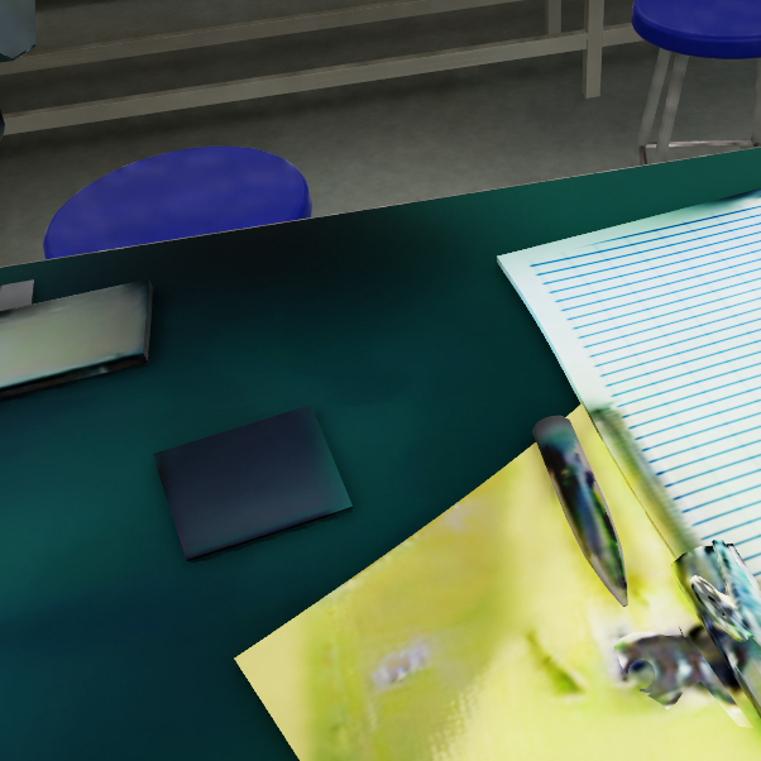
Of the dark grey square card at <215, 507> and the dark pen at <607, 560>, the shallower in depth is the dark pen.
Looking through the camera, the grey flat bar at <87, 330> is about 0.330 m away.
The straight-line distance between the grey flat bar at <87, 330> and the dark grey square card at <215, 507> is 0.120 m.
The breadth of the dark grey square card at <215, 507> is about 0.057 m.
The dark pen at <607, 560> measures 0.014 m across.
